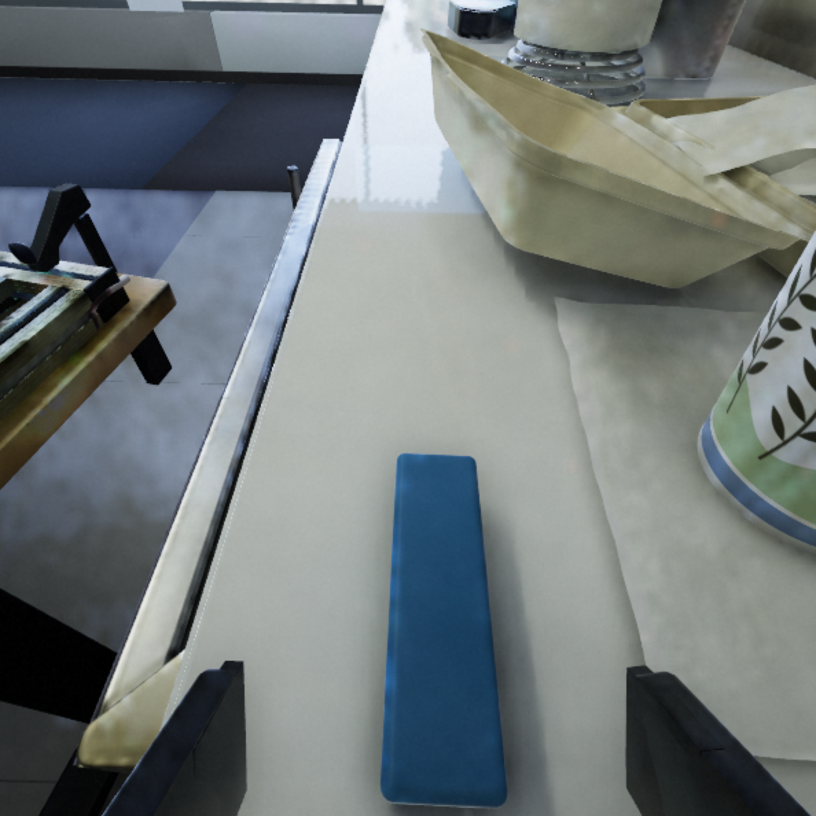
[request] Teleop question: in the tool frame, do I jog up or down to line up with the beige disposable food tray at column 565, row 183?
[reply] Up
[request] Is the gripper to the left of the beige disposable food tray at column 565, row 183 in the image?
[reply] Yes
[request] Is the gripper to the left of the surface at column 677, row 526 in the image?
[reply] Yes
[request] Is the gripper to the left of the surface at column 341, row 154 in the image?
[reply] No
